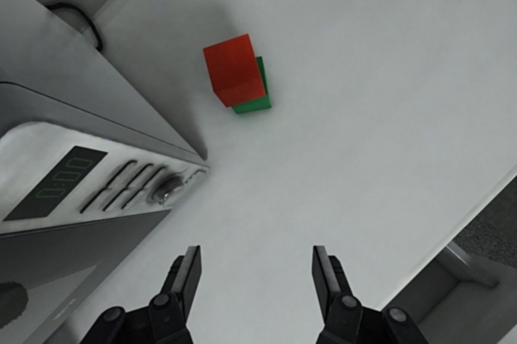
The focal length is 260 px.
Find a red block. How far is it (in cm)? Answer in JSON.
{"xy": [232, 55], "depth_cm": 25.7}
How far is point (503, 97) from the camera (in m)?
0.311
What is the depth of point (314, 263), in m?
0.153
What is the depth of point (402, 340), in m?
0.098
